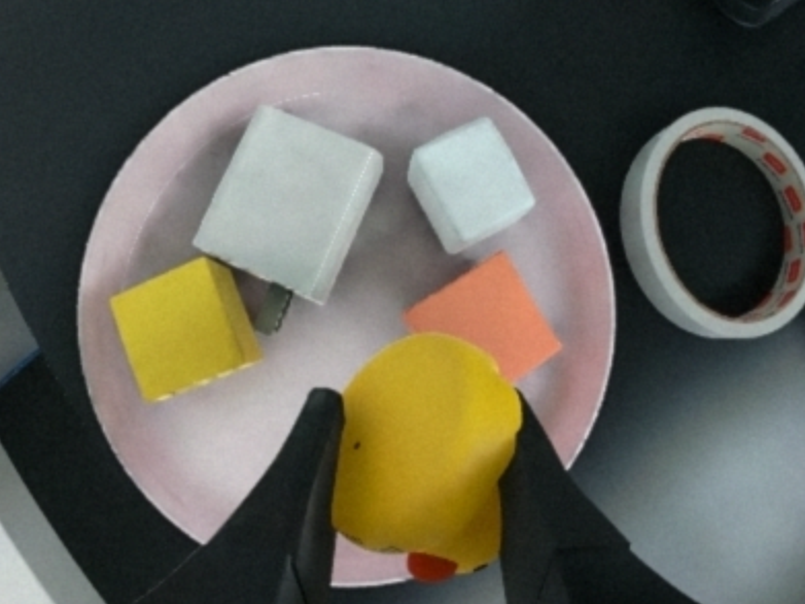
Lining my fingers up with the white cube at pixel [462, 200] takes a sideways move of 16 mm right.
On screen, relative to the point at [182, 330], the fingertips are lower.
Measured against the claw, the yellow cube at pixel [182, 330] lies left.
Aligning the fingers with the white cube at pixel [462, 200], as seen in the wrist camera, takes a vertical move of 20 mm up.
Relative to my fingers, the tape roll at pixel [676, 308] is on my right.
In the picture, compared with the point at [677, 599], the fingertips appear higher.
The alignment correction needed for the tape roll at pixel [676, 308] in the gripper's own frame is 97 mm right and 21 mm down.
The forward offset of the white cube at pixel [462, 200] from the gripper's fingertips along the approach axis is 71 mm.
